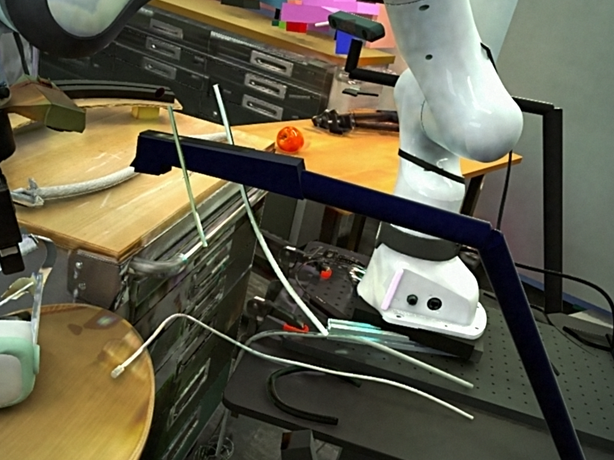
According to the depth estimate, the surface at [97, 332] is 88.5 centimeters from the camera.
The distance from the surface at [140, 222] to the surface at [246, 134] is 58.9 centimeters.
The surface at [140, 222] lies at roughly 100.0 centimeters from the camera.
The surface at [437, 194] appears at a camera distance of 102.0 centimeters.
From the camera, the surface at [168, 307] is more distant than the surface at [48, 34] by 56.5 centimeters.
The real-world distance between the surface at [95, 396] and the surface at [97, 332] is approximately 11.1 centimeters.
